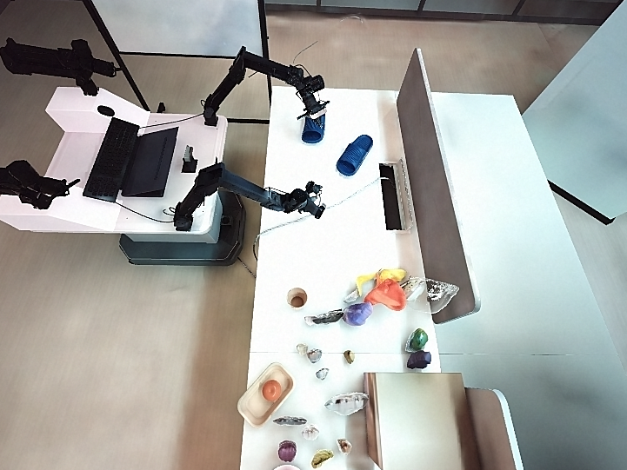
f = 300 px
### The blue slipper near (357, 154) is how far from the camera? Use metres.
It's 1.43 m away.

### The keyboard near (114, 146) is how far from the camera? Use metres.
It's 1.35 m away.

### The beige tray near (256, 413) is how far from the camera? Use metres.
It's 1.03 m away.

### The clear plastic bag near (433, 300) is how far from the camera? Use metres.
It's 0.99 m away.

